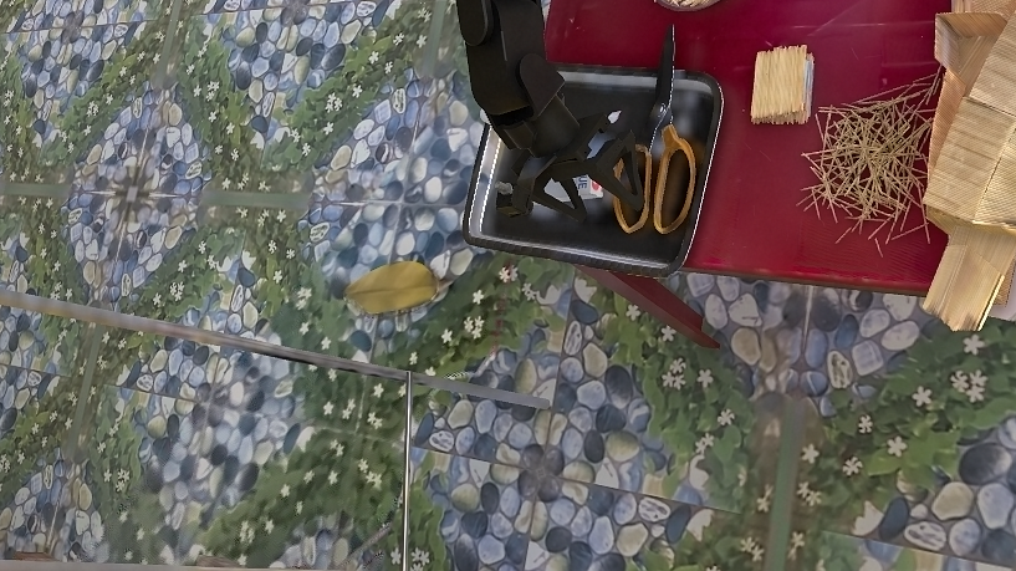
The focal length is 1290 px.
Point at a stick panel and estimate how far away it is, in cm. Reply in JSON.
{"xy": [782, 92], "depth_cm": 128.4}
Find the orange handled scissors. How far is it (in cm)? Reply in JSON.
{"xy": [655, 118], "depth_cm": 136.1}
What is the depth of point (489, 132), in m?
1.501
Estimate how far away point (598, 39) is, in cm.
146.2
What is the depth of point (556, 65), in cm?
146.5
